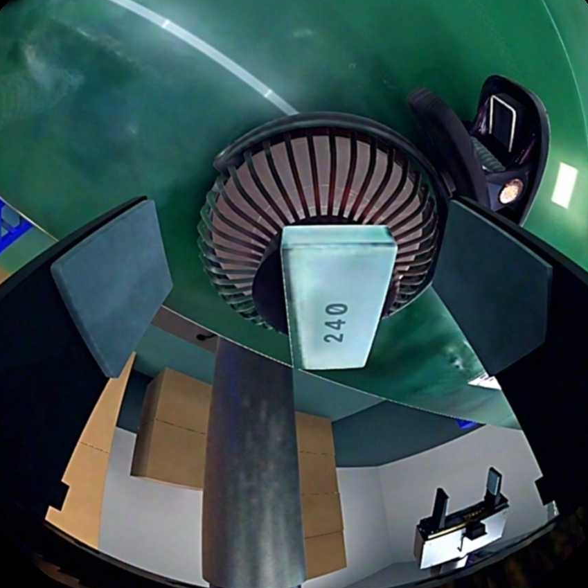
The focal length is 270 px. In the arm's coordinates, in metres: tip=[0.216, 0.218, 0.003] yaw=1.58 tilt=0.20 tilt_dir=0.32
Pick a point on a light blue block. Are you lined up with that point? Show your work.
Light blue block: at (340, 300)
Going straight down, the gripper lands at: (293, 173)
Error right in the image: about 0.018 m
Error up in the image: about -0.040 m
Image right, in the arm's axes = (cos(yaw), sin(yaw)) = (cos(1.58), sin(1.58)) = (-0.009, 1.000)
Image up, in the arm's axes = (-sin(yaw), cos(yaw)) = (-1.000, -0.009)
Move = error right * image right + error up * image up = 0.018 * (-0.009, 1.000) + (-0.040) * (-1.000, -0.009) = (0.040, 0.018) m
Target = tip + move = (0.216, 0.218) + (0.040, 0.018) = (0.256, 0.236) m
Distance to move = sqrt(0.040^2 + 0.018^2) = 0.044 m
Lined up (within 0.02 m)? 0.044 >= 0.02, so no
